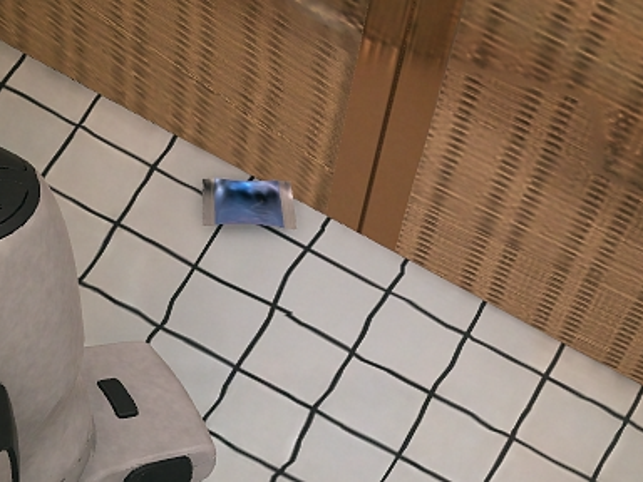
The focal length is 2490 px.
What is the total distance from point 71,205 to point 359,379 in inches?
7.04

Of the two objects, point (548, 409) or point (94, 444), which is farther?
point (548, 409)

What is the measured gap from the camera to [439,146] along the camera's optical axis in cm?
173.3

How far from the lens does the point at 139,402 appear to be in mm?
963

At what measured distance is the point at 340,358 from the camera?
130.0 cm

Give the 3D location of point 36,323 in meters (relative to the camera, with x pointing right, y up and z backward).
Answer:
(-0.097, -0.028, -0.850)

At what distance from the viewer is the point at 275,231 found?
1322mm

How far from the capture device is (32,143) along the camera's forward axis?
4.371 ft

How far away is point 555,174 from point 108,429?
792 millimetres

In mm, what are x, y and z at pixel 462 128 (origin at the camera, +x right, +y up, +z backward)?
(96, 77, -1695)

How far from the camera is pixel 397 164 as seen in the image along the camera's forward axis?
1783 millimetres

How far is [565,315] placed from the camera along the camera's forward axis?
74.17 inches

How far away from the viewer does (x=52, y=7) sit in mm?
1951

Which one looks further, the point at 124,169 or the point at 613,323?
the point at 613,323

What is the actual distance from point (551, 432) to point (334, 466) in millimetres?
115

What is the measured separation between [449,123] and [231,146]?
1.012 ft

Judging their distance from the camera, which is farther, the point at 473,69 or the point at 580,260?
the point at 580,260

